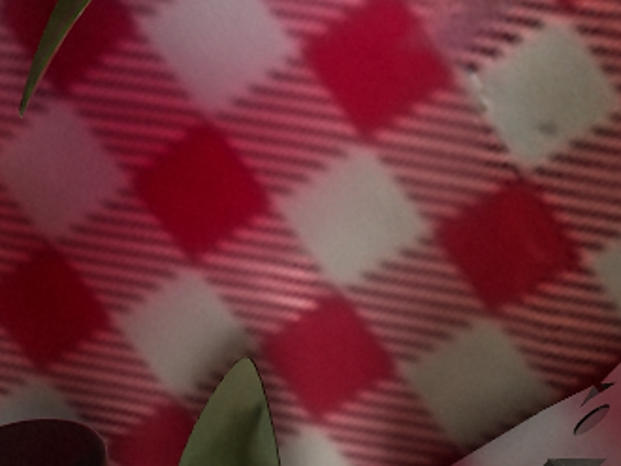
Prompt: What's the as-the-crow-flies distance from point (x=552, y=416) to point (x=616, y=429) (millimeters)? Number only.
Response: 19

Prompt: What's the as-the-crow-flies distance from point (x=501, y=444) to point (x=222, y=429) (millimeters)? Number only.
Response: 29

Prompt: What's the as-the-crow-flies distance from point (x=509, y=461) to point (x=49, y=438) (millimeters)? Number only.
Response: 46

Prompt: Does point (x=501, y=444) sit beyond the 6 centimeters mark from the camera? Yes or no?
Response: Yes

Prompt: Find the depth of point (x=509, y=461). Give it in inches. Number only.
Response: 4.6

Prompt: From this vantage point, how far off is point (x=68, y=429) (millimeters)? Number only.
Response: 130

